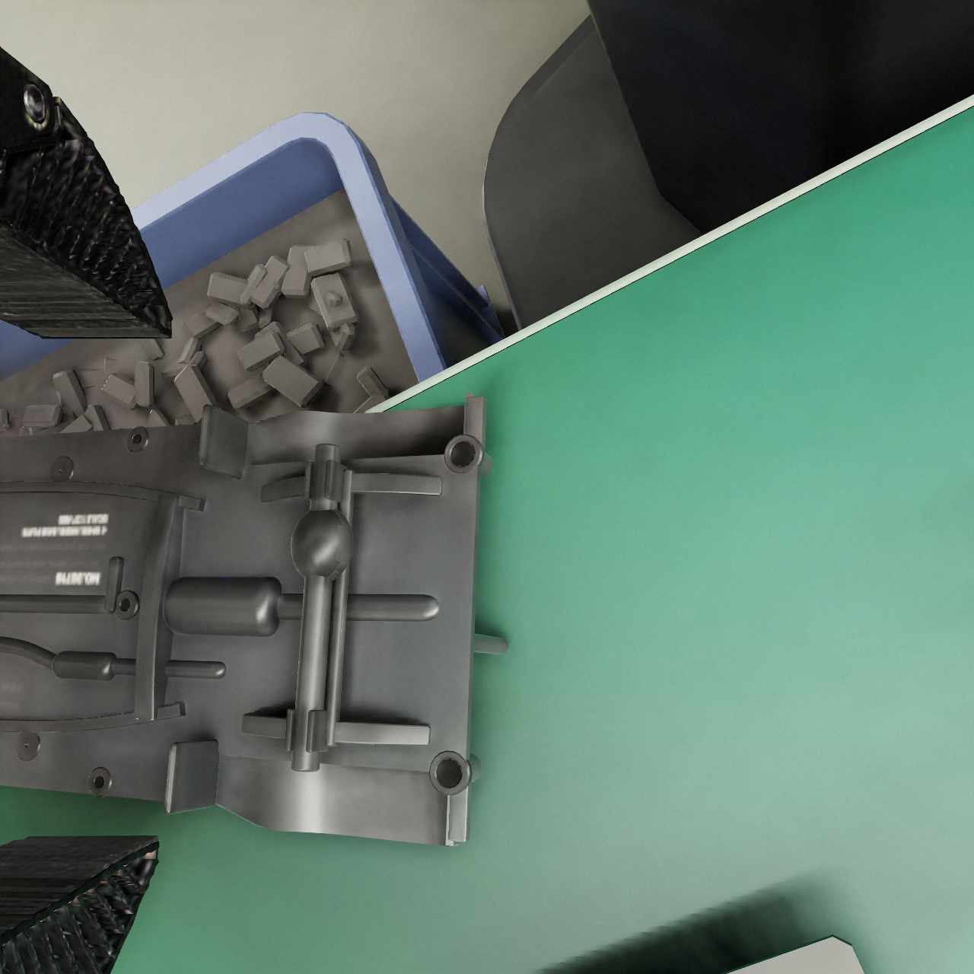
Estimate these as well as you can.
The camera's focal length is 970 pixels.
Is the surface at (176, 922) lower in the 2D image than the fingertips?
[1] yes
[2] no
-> [1] yes
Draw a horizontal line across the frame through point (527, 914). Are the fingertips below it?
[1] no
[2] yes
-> [1] no
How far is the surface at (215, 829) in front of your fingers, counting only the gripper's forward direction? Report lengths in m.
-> 0.008 m
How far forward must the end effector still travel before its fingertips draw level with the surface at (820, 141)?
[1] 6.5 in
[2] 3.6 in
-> [1] 6.5 in
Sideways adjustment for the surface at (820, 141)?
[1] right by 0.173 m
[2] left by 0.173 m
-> [1] right by 0.173 m
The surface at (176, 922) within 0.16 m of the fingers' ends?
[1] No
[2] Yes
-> [2] Yes
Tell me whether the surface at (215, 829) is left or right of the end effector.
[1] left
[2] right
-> [2] right
